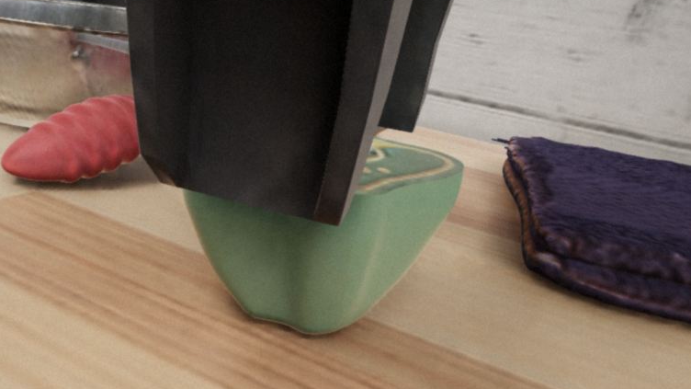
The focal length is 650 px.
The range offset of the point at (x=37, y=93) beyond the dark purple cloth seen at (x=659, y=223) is 2.6 cm.
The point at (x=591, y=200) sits 15.1 cm from the camera.
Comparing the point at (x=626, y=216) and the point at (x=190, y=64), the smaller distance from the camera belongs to the point at (x=190, y=64).
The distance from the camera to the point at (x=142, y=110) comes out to 6.4 cm.
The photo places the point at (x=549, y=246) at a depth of 12.3 cm.
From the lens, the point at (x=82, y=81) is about 16.8 cm away.
